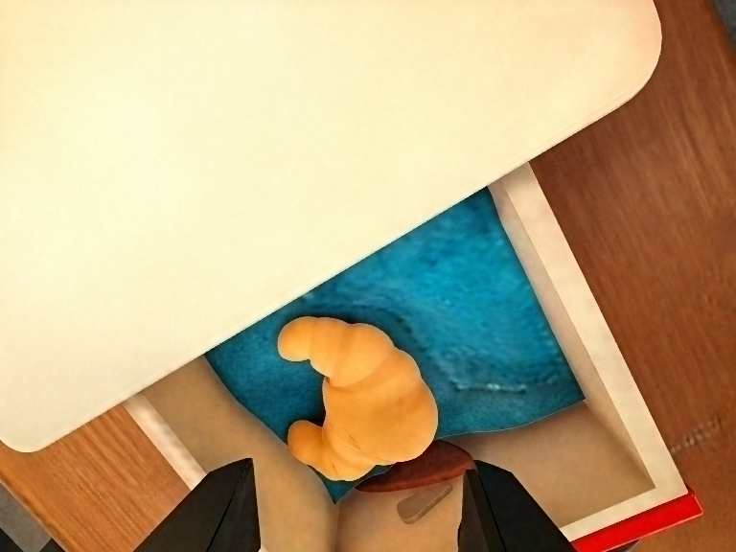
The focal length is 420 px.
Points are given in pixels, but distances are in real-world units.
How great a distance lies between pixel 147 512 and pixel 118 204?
21.9 centimetres

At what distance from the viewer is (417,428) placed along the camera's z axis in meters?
0.128

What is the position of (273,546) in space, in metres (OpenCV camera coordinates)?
(-0.028, 0.079, 0.124)

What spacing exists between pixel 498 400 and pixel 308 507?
0.078 metres

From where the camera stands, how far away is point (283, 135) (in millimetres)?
75

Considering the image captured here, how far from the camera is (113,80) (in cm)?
7.3

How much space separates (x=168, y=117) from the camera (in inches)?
2.93

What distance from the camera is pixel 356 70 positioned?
0.071m

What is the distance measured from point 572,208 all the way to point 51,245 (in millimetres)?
178

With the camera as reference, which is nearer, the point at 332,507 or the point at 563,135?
the point at 563,135

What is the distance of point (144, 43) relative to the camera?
7.2cm

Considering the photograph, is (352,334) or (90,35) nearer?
(90,35)

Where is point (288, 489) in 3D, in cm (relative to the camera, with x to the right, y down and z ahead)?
(-2.7, 7.4, 14.6)

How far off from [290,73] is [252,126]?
0.037ft

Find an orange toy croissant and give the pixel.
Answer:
[363,425]

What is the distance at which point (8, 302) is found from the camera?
0.279ft

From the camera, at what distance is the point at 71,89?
0.243 feet

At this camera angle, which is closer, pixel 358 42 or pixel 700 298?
pixel 358 42
